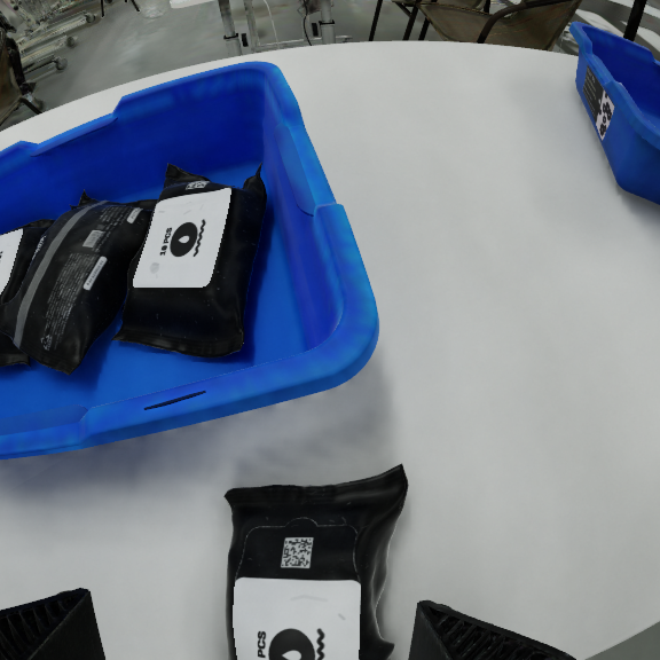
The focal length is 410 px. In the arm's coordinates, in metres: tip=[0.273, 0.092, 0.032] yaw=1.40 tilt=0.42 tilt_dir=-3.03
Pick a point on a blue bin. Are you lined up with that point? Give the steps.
Blue bin: at (639, 115)
Where the gripper would land: (278, 589)
Gap right in the image ≈ 0.267 m
Gap up in the image ≈ 0.254 m
Image right, in the arm's axes = (cos(yaw), sin(yaw)) = (cos(1.40), sin(1.40)) = (0.170, 0.985)
Image up, in the arm's axes = (-sin(yaw), cos(yaw)) = (-0.985, 0.170)
Move = gap right × image right + gap up × image up = 0.267 × (0.170, 0.985) + 0.254 × (-0.985, 0.170) = (-0.205, 0.306) m
Goal = tip + move = (0.273, 0.092) + (-0.205, 0.306) = (0.068, 0.398) m
Distance to move = √((-0.205)² + 0.306²) = 0.368 m
Lined up (within 0.02 m)? 0.368 ≥ 0.02, so no
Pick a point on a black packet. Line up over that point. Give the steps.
Black packet: at (191, 290)
Where the gripper would land: (278, 589)
Gap right in the image ≈ -0.051 m
Gap up in the image ≈ 0.147 m
Image right, in the arm's axes = (cos(yaw), sin(yaw)) = (cos(1.40), sin(1.40)) = (0.170, 0.985)
Image up, in the arm's axes = (-sin(yaw), cos(yaw)) = (-0.985, 0.170)
Move = gap right × image right + gap up × image up = -0.051 × (0.170, 0.985) + 0.147 × (-0.985, 0.170) = (-0.153, -0.025) m
Goal = tip + move = (0.273, 0.092) + (-0.153, -0.025) = (0.120, 0.067) m
Distance to move = √((-0.153)² + (-0.025)²) = 0.155 m
Already lined up (within 0.02 m)? 0.155 ≥ 0.02, so no
